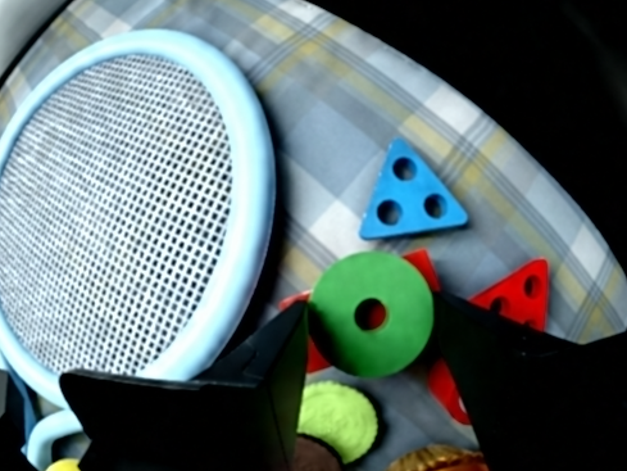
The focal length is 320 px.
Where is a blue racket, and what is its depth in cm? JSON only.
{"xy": [257, 163], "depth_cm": 13.3}
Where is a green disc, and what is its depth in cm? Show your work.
Location: (416, 303)
Endpoints: (370, 251), (370, 377)
Size in the image = 377 − 251 = 126 px
Real size ≈ 4.3 cm
Distance from the camera = focal length × real size / size in the image = 320 × 4.3 / 126 = 10.9 cm
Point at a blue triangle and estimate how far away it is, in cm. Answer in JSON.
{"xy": [453, 212], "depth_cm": 14.1}
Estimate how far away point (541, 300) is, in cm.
13.7
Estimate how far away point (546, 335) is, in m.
0.063
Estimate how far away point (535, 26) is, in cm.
37.0
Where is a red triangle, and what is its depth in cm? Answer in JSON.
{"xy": [517, 307], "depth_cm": 13.6}
